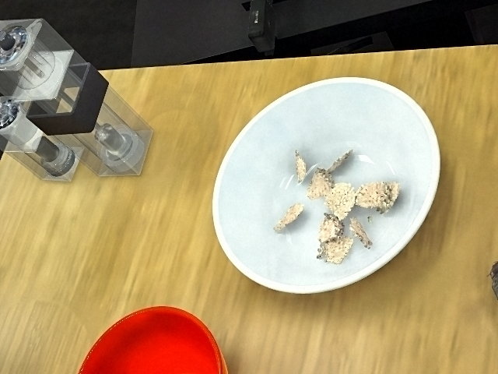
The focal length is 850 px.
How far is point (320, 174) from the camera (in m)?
0.605
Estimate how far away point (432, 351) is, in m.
0.517
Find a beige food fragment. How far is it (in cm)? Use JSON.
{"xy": [359, 230], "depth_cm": 56.6}
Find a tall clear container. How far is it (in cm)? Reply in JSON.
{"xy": [105, 128], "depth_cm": 65.6}
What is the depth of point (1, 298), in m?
0.699
